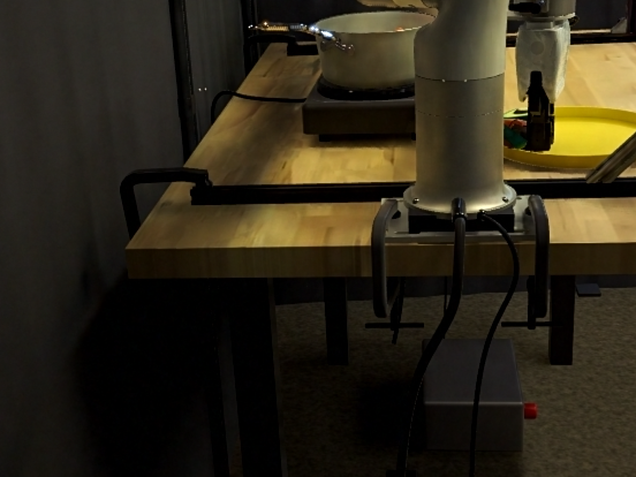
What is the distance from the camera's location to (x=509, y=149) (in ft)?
4.43

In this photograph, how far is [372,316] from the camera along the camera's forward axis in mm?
2691

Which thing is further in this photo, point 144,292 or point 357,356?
point 357,356

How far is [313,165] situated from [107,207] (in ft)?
0.94

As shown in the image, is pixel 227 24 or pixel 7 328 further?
pixel 227 24

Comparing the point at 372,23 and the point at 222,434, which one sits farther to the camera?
the point at 222,434

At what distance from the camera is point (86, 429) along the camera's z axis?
128.7 cm

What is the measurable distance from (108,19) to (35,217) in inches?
13.48

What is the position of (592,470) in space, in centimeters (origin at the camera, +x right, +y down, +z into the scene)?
(53.3, 45.0, 200.6)

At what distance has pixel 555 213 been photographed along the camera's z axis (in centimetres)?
117.9

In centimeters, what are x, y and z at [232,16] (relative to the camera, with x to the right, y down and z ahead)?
(-19.5, -50.3, 230.7)

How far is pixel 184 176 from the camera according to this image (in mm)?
1257

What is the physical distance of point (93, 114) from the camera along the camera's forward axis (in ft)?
4.26

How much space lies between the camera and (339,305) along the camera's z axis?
2.39 meters

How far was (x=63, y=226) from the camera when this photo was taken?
1.21m

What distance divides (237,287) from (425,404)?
3.067 feet

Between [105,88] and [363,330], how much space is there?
1414mm
